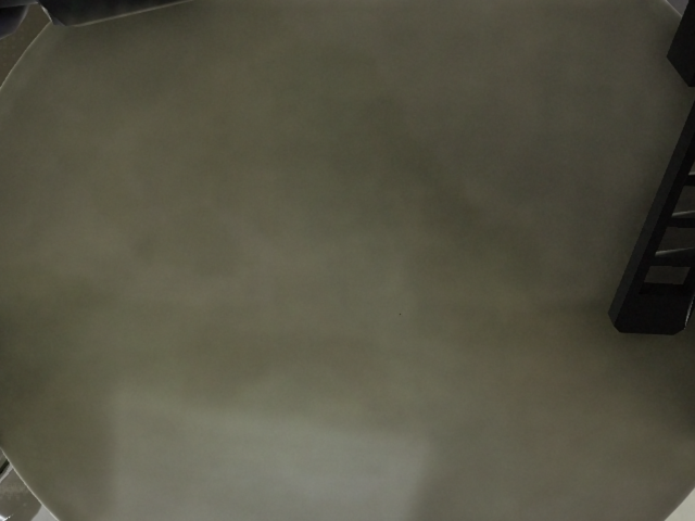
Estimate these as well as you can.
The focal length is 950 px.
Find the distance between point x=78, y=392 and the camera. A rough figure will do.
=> Roughly 10 cm
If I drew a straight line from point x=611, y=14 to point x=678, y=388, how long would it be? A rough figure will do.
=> Roughly 4 cm
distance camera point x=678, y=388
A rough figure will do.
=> Roughly 10 cm
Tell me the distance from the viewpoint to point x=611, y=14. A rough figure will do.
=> Roughly 9 cm
